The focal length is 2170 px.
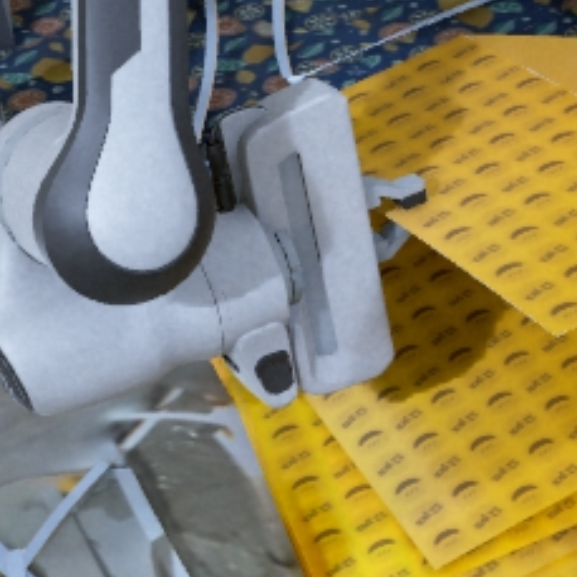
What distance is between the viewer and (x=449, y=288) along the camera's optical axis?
1605 mm

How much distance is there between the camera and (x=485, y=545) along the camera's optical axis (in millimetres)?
1412

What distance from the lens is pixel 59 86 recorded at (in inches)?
81.57

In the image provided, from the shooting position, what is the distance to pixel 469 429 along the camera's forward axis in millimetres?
1486

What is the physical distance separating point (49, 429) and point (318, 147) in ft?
1.353

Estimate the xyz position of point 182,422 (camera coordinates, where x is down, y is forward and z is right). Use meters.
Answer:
(0.099, 1.615, -0.078)

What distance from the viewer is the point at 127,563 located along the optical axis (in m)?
1.490

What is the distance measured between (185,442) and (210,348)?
0.290 m

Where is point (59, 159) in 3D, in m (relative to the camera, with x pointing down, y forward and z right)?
(-0.070, 1.186, -0.125)

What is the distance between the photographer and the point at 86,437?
5.301 ft

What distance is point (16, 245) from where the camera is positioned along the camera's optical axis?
4.178ft

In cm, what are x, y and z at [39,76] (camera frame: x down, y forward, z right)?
(-20.3, 209.6, -24.0)

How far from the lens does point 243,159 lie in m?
1.308

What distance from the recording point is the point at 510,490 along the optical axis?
4.701ft
